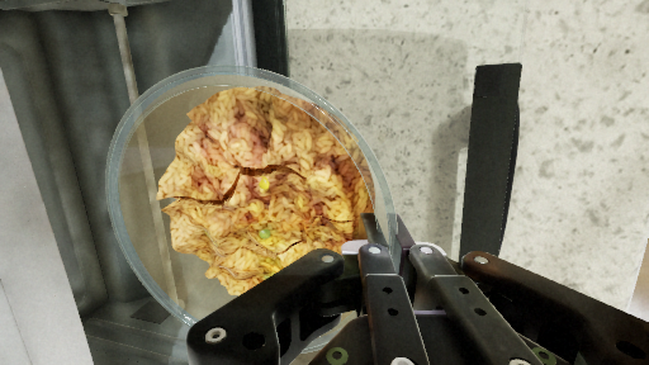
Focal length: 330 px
Q: Where along the depth axis is the surface at (203, 205), counting from the camera? In m, please.
A: about 0.197 meters
Q: What depth does the camera see the surface at (389, 275) at? In m, please.
A: about 0.102 meters
Q: Estimate the distance between the camera and the surface at (148, 354). In m, please.
A: about 0.272 meters
Q: Which one is closer to the lens, the surface at (64, 274) or the surface at (209, 213), in this image?
A: the surface at (64, 274)
Q: Tell me the distance from the viewpoint to the surface at (478, 93). In m, please.
A: about 0.191 meters
Q: Guess how far the surface at (501, 132) is from the lens. In m, please.
A: about 0.192 meters
Q: Between the surface at (148, 354) and the surface at (209, 213), what's the distance? In m, please.
A: about 0.167 meters
